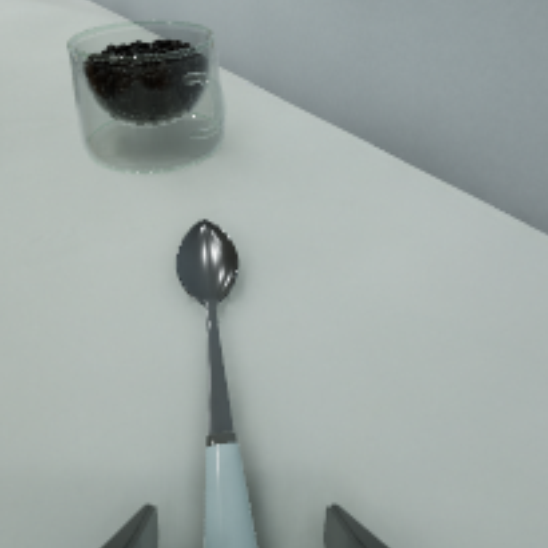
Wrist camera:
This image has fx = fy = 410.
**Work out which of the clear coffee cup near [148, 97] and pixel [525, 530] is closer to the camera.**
Pixel [525, 530] is nearer the lens.

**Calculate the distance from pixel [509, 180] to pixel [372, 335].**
It's about 146 mm.

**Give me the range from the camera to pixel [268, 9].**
Roughly 323 mm from the viewpoint.

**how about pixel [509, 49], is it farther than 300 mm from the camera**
no

